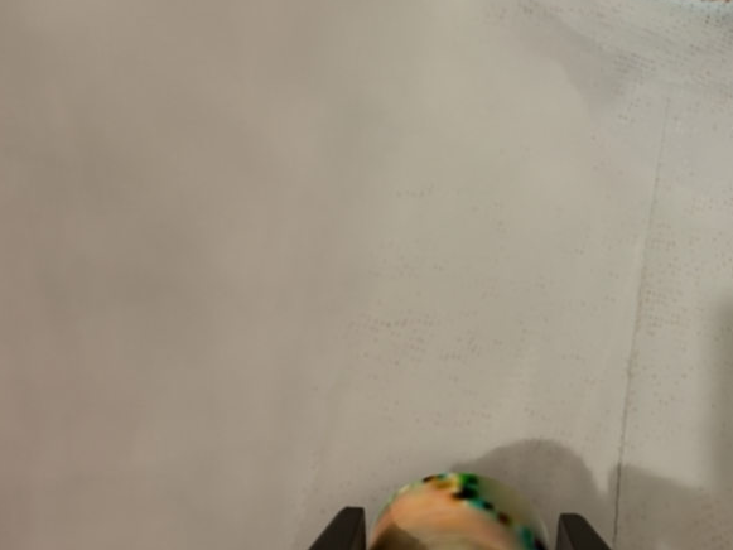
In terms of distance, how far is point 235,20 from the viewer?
13.1 centimetres

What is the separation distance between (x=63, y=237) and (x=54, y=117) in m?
0.020

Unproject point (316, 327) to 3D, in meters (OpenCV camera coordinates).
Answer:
(-0.009, 0.010, 0.139)

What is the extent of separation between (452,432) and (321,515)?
0.097 feet

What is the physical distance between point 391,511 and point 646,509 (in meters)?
0.065

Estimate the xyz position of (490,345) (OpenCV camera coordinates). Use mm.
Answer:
(25, 14, 145)

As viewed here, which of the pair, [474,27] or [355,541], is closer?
[355,541]

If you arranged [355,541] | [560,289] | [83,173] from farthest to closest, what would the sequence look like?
[560,289]
[83,173]
[355,541]

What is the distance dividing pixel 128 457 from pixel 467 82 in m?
0.093

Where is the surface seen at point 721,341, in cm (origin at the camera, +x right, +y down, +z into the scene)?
(7.7, 1.4, 15.0)

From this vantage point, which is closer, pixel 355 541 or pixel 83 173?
pixel 355 541

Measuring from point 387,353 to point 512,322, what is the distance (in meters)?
0.027

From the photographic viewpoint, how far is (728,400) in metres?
0.147

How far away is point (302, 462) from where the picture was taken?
13.7cm

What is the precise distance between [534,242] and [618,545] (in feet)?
0.203

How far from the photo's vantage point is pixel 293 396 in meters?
0.138

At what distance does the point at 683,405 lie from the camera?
0.146 metres

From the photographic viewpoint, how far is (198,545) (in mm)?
130

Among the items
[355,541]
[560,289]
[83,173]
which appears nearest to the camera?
[355,541]

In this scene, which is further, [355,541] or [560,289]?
[560,289]

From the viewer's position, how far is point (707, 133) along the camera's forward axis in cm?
14.9

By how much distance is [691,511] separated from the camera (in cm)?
14.0

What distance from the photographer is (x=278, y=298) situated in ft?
0.451
